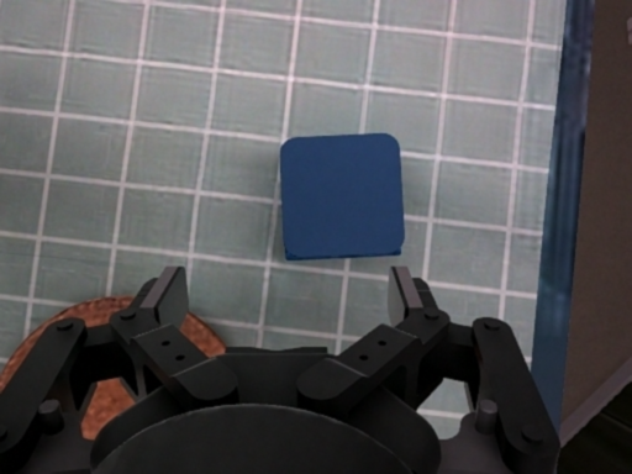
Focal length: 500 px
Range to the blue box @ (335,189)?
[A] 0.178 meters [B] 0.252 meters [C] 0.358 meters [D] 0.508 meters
B
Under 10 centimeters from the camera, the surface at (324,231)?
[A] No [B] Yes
A
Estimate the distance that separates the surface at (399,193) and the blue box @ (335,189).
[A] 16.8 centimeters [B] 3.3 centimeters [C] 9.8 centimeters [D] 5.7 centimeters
B
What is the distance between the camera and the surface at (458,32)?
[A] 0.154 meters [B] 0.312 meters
B
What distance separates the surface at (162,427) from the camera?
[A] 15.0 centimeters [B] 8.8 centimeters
B
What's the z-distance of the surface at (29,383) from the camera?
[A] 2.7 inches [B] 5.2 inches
B
